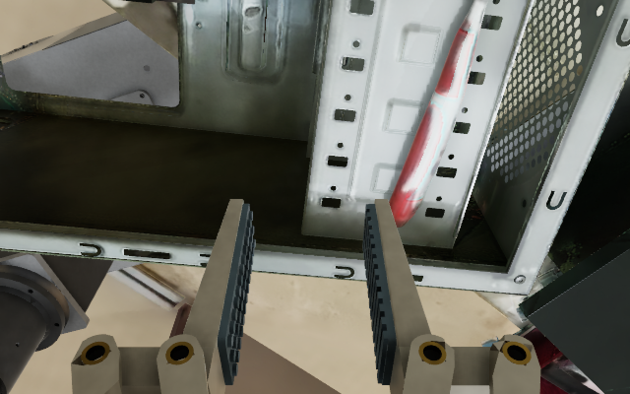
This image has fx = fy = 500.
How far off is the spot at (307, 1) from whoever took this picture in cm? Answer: Approximately 34.6 centimetres.
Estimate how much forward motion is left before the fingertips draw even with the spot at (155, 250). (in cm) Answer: Approximately 5.6 centimetres.
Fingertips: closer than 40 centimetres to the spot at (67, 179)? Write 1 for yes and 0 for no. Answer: 1
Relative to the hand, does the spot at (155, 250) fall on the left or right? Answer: Left.
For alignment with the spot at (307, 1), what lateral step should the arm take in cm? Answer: 0.3 centimetres left.
